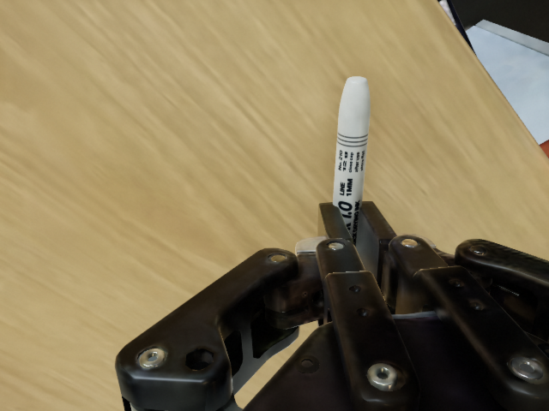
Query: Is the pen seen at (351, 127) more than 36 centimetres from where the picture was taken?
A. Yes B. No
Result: B
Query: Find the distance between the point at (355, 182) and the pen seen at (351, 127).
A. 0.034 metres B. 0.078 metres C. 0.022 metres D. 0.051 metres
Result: C
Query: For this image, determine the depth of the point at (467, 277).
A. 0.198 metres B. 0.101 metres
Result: B
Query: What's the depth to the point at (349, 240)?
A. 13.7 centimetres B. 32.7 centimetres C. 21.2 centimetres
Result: A
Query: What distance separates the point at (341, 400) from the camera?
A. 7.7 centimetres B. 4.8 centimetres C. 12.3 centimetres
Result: A
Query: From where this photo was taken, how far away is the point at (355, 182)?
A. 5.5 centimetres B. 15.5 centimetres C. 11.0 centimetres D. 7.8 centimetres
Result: B
